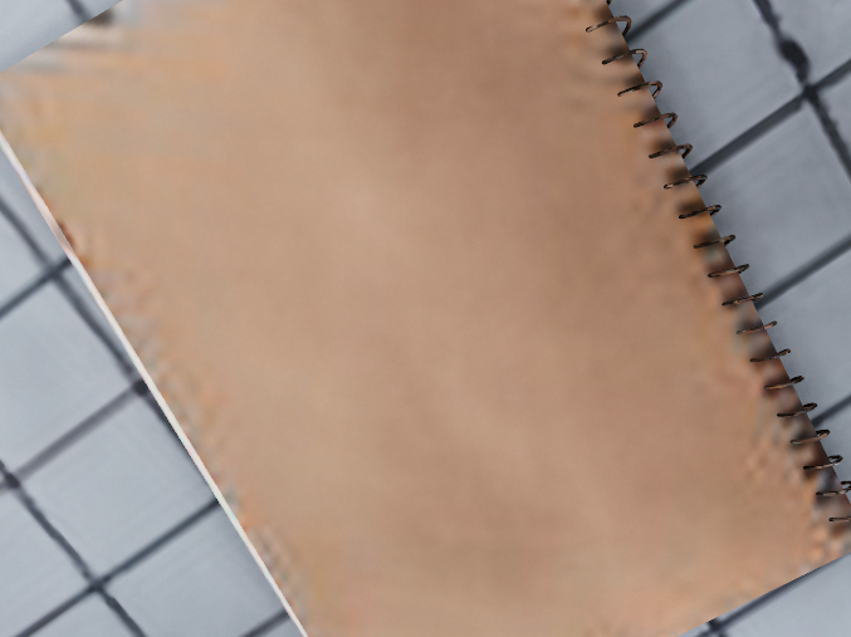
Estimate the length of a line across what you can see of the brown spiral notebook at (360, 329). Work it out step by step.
True span ≈ 14.9 cm
Endpoints: (169, 423), (688, 170)
Span in pixels = sqrt((688 - 169)^2 + (423 - 170)^2) = 577 px
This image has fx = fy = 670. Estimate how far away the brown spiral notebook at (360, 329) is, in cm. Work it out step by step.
Distance = focal length * true span / span in pixels = 670 * 14.9 / 577 = 17.3 cm
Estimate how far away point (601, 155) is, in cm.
16.7
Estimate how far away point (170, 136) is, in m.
0.17
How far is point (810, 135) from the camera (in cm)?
17.9
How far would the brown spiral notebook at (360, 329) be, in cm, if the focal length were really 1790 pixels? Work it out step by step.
Distance = focal length * true span / span in pixels = 1790 * 14.9 / 577 = 46.2 cm
